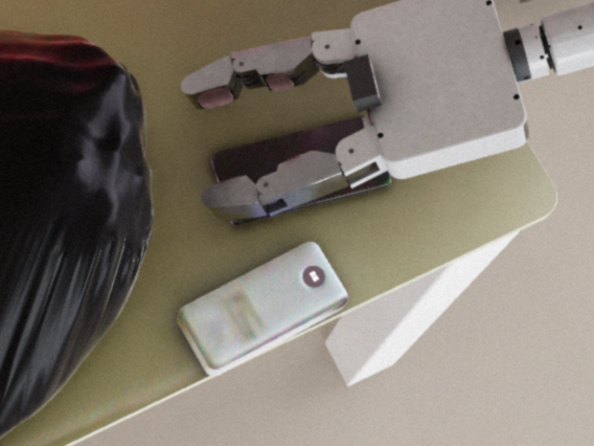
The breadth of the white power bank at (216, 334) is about 70 mm.
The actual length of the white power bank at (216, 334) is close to 151 mm.
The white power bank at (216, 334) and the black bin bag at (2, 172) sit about 267 mm from each other.
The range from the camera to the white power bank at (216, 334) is 1197 mm.
